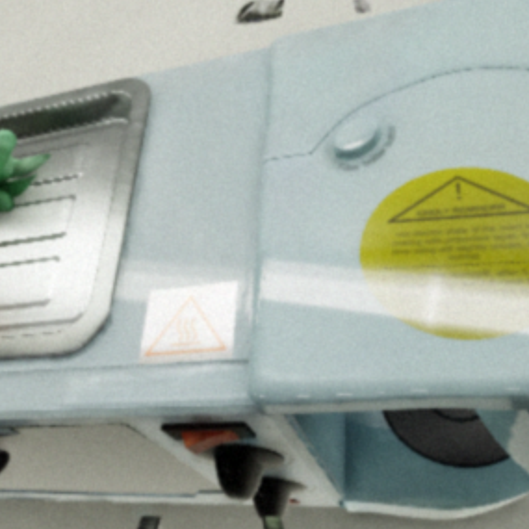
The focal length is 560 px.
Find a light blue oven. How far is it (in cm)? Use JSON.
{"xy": [335, 270], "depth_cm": 19.0}
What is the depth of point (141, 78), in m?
0.29
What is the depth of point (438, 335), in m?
0.17
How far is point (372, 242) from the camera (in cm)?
19.1
